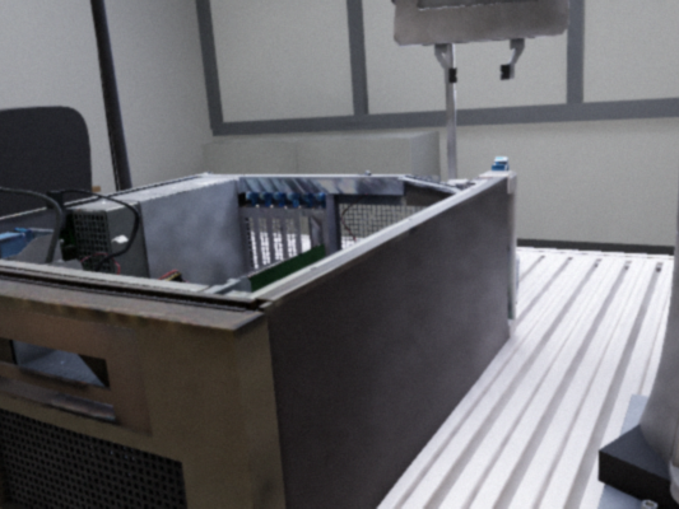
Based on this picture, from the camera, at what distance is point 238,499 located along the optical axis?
30.7cm

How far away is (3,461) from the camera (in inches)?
16.63

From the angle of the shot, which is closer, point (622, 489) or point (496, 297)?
point (622, 489)

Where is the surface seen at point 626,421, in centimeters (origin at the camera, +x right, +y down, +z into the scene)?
(21.7, 12.7, 49.4)

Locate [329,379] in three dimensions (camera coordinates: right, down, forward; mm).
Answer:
(-6, 70, 360)

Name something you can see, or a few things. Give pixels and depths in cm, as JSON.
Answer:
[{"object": "black wire", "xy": [56, 195], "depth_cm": 54.4}]

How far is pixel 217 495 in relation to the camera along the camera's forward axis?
12.36 inches

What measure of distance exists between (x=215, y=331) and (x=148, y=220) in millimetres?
437

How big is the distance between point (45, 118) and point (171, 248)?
1.709 m

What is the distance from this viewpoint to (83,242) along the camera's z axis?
2.274ft

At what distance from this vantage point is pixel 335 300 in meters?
0.360

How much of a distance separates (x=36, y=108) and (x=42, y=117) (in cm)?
3.8

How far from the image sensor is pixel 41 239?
57.9cm

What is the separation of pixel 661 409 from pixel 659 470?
0.038 m

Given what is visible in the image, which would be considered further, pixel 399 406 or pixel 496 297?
pixel 496 297

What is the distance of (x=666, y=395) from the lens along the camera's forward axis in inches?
15.88

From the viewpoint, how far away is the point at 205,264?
77.4 centimetres

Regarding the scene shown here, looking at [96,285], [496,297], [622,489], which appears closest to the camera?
[96,285]
